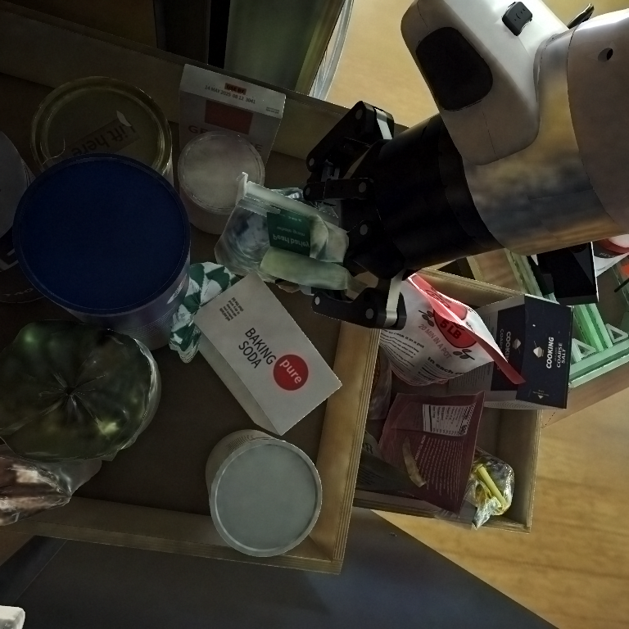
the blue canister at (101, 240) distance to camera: 24 cm
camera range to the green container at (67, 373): 27 cm
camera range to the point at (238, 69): 43 cm
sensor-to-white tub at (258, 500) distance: 31 cm
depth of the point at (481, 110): 21 cm
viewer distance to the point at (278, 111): 37 cm
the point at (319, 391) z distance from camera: 33 cm
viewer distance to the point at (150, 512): 39 cm
